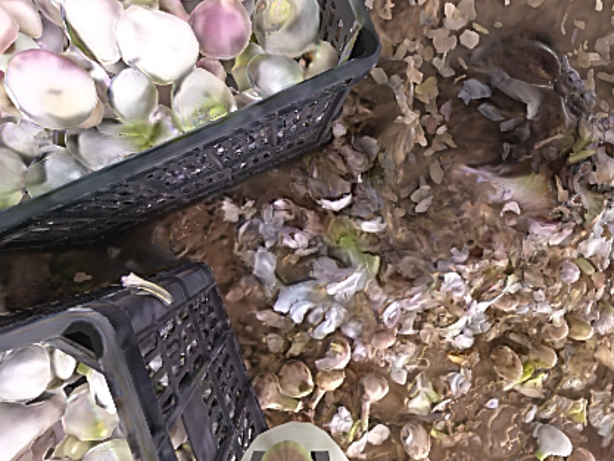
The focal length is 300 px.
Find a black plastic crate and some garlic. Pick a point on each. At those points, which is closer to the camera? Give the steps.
Black plastic crate: pixel (120, 323), depth ≈ 19.9 cm
Garlic: pixel (175, 43), depth ≈ 24.5 cm
Depths: 19.9 < 24.5
Closer to the camera: black plastic crate
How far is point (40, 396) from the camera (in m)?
0.25
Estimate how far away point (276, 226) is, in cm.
47.0
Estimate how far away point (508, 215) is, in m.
0.47
